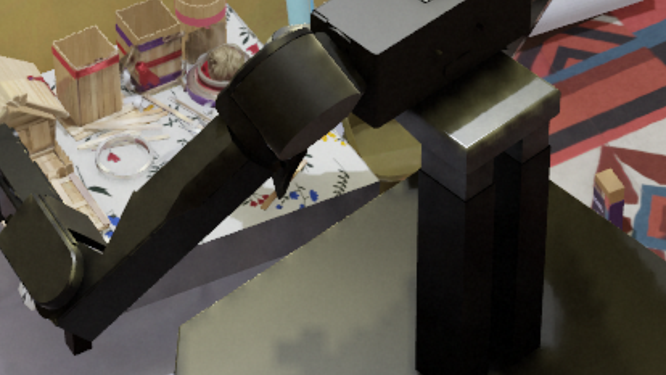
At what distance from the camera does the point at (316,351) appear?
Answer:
That's 404 cm.
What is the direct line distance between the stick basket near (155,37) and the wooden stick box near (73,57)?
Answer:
Close to 12 cm.
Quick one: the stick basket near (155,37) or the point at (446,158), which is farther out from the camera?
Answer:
The stick basket near (155,37), by depth.
